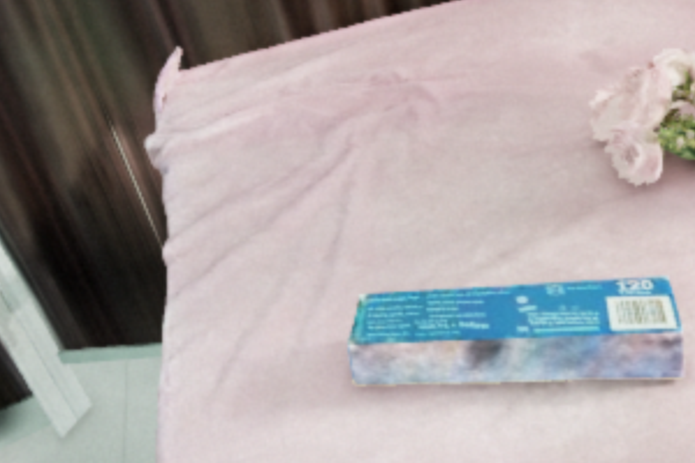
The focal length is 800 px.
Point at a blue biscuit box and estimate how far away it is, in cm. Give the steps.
Position in the image: (471, 334)
Edge pixels: (350, 333), (682, 327)
Size in pixels = √((682 - 350)² + (333 - 327)²) = 332 px
Actual size ≈ 21.1 cm
Distance = focal length × actual size / size in pixels = 800 × 21.1 / 332 = 50.8 cm
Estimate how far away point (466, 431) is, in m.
0.512
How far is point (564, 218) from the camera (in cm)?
66.4
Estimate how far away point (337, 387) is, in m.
0.559
